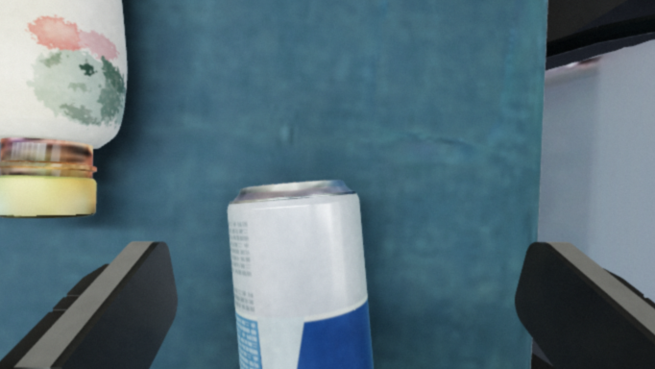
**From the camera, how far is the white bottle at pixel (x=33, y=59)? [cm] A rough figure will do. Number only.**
14

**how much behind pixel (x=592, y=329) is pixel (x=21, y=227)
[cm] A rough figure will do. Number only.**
13

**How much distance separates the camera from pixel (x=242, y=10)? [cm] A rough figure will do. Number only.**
21

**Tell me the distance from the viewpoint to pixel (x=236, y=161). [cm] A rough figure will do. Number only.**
21

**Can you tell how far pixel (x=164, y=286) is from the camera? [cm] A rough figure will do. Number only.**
8

